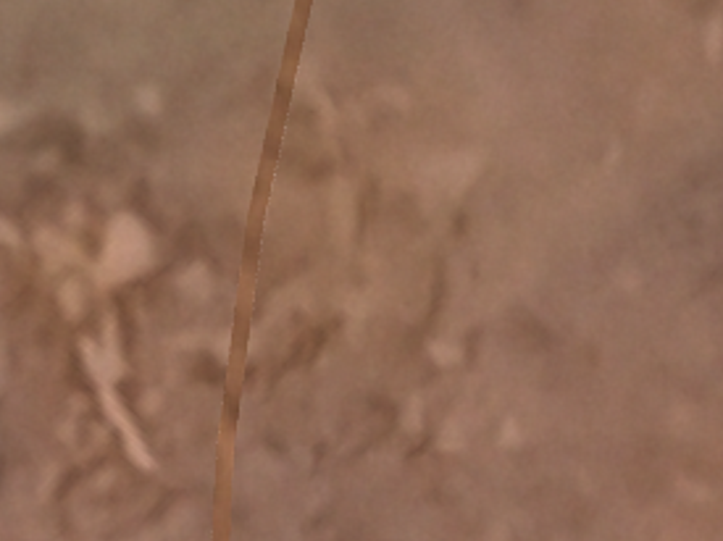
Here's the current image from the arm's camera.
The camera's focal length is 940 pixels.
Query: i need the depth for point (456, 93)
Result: 277 millimeters
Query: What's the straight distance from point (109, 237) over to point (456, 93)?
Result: 105 millimeters
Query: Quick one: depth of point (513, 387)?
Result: 271 millimeters
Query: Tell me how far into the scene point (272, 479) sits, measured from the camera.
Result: 250 millimeters
